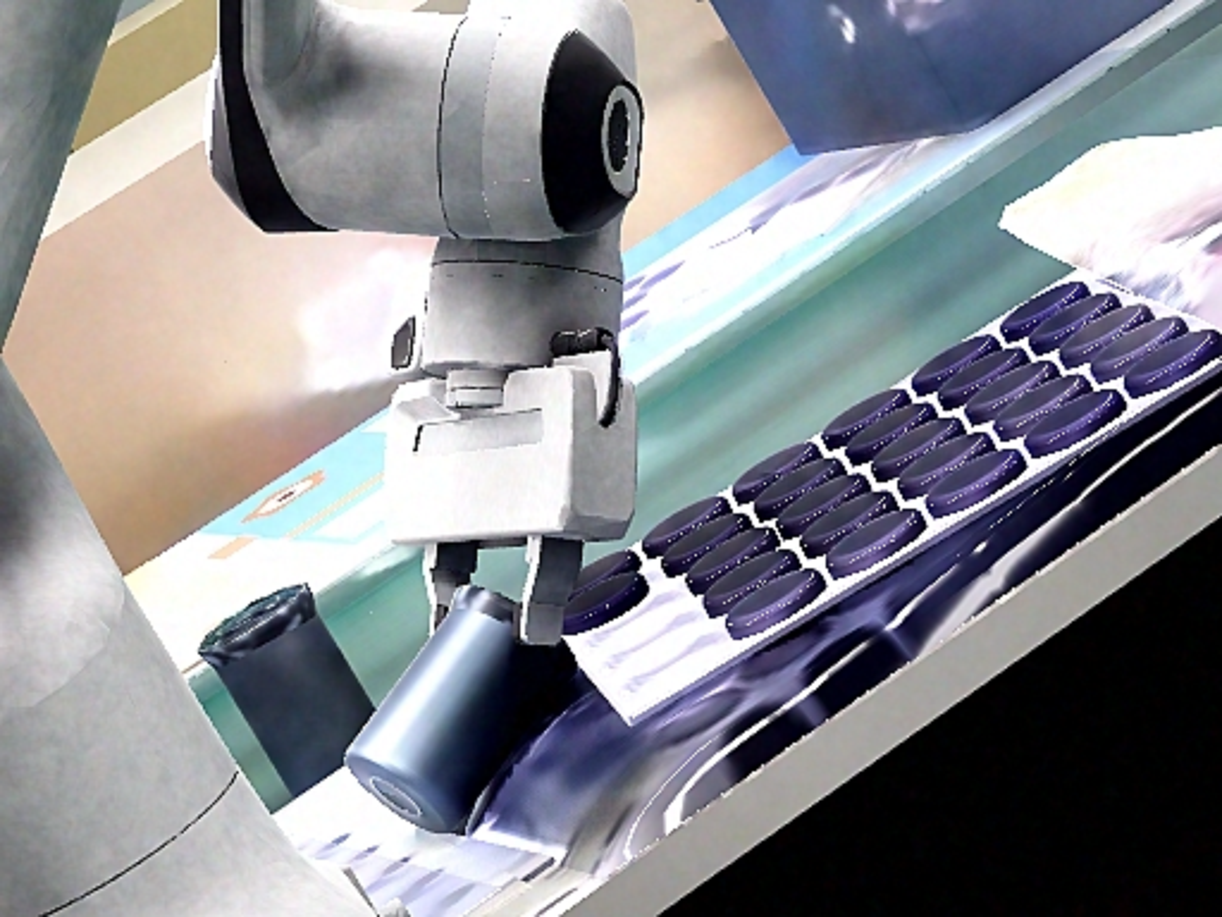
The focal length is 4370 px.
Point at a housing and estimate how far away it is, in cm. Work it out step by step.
Location: (466, 734)
Edges: (406, 673), (513, 749)
Span in pixels = sqrt((513 - 406)**2 + (749 - 673)**2) = 131 px
Real span ~ 5.8 cm
Distance = focal length * real span / span in pixels = 4370 * 5.8 / 131 = 193.5 cm
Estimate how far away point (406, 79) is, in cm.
185.6
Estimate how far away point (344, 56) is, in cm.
186.6
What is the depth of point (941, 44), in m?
2.822
